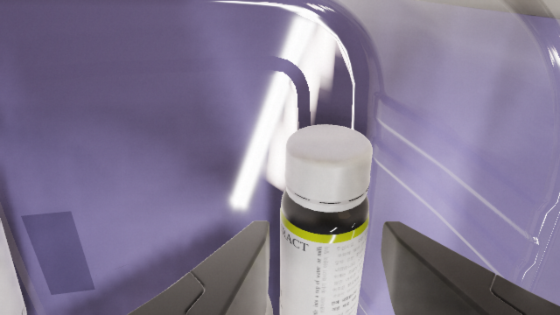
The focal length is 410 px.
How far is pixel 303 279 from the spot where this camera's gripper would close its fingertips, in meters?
0.012

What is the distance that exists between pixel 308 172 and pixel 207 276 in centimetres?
3.2

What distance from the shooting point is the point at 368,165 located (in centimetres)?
9.5

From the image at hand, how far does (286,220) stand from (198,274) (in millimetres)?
34

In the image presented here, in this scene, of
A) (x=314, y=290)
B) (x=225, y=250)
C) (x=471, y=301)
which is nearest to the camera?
(x=471, y=301)

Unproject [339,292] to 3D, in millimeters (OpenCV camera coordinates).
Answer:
(16, 36, 108)

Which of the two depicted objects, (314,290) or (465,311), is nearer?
(465,311)

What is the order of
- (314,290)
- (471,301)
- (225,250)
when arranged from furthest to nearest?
(314,290)
(225,250)
(471,301)

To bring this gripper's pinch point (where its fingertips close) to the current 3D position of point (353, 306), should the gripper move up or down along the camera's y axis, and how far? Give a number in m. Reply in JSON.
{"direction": "down", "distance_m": 0.020}

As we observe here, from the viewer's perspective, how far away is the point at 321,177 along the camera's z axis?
9.2 cm

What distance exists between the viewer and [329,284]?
4.16 inches

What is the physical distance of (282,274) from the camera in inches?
4.52

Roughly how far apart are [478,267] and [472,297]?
1.4 cm

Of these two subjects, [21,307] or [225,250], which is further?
[21,307]

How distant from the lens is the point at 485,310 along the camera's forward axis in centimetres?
6.2

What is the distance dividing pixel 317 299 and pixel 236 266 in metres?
0.040

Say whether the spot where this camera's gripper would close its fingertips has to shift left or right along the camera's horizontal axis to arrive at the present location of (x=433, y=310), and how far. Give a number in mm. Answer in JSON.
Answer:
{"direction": "right", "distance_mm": 17}

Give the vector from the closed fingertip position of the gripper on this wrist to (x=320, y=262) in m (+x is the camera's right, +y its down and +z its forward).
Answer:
(-0.002, 0.004, -0.008)

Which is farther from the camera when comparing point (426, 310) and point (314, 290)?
point (314, 290)

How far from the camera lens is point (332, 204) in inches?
3.73

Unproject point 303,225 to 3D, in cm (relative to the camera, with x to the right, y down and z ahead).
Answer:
(0.6, 1.6, 9.9)

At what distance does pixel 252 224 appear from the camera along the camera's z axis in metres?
0.103

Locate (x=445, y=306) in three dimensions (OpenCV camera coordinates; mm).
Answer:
(29, 26, 72)

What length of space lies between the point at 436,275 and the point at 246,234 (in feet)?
0.139

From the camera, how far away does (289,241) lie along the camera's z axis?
105mm

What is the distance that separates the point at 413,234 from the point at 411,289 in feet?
0.046

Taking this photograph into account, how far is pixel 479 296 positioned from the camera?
66mm
